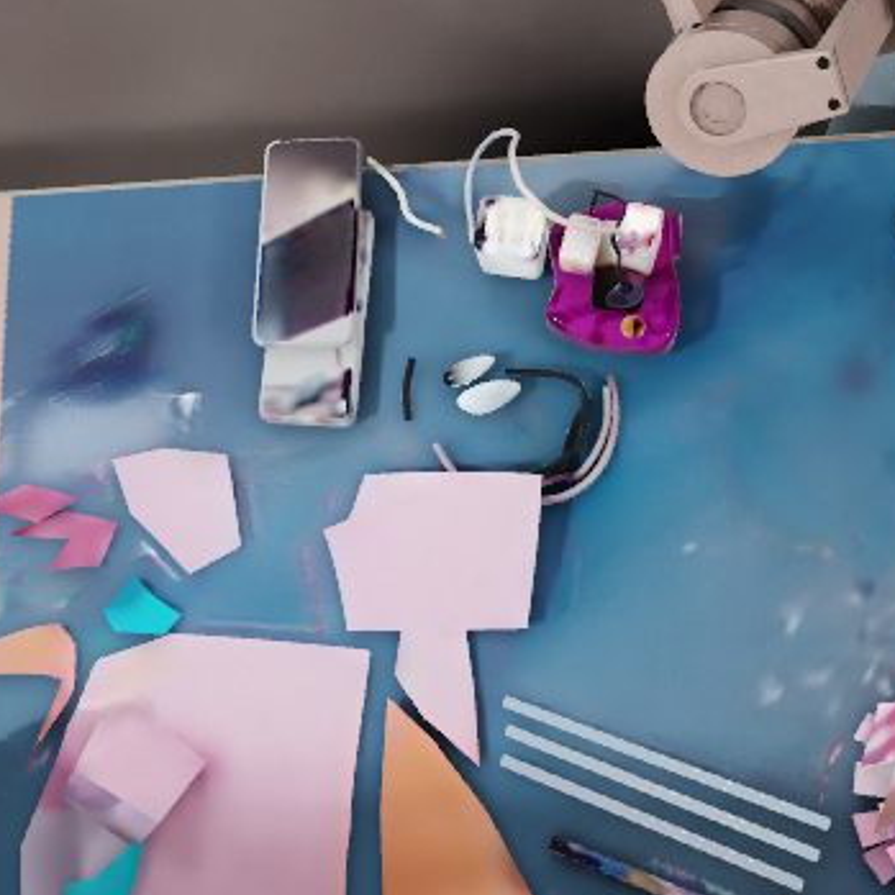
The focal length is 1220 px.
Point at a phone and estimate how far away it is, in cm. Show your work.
Pixel: (303, 216)
Endpoints: (259, 241), (358, 245)
Span in pixels = √((358 - 259)² + (245 - 241)²) = 99 px
Physical span ≈ 7.4 cm
Depth = focal length × physical span / span in pixels = 1220 × 7.4 / 99 = 91.2 cm
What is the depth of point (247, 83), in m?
1.824
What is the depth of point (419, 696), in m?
0.799
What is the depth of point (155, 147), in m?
1.816
